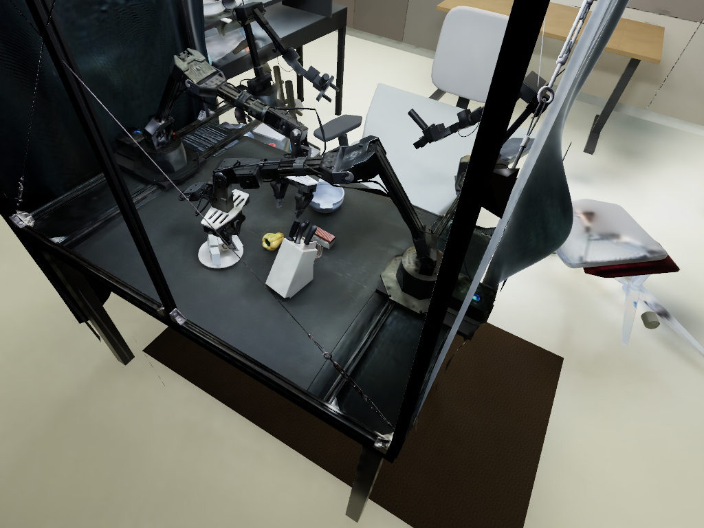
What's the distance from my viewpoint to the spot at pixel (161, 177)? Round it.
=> 133 centimeters
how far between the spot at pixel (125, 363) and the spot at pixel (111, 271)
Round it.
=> 80 centimeters
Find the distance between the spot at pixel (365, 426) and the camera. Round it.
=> 85 centimeters
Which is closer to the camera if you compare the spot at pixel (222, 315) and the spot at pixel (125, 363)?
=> the spot at pixel (222, 315)
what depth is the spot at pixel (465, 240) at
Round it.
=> 41 centimeters
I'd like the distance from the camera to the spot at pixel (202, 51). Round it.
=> 161 centimeters
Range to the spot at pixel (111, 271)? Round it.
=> 110 centimeters
